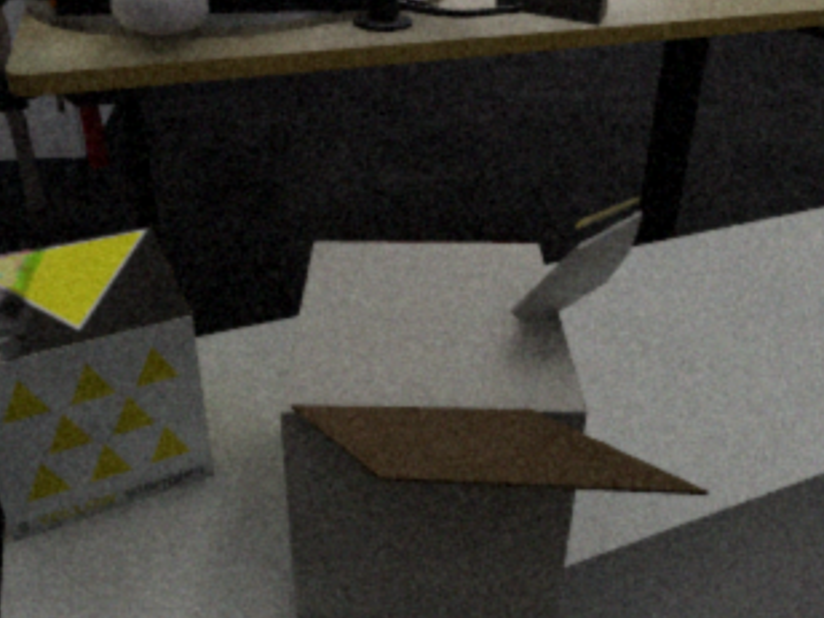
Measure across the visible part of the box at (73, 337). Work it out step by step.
True size ≈ 16.4 cm
Endpoints: (44, 246), (126, 505)
Apparent size = √((126 - 44)² + (505 - 246)²) = 272 px
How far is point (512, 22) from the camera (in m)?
0.836
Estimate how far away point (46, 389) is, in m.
0.425
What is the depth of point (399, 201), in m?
2.219
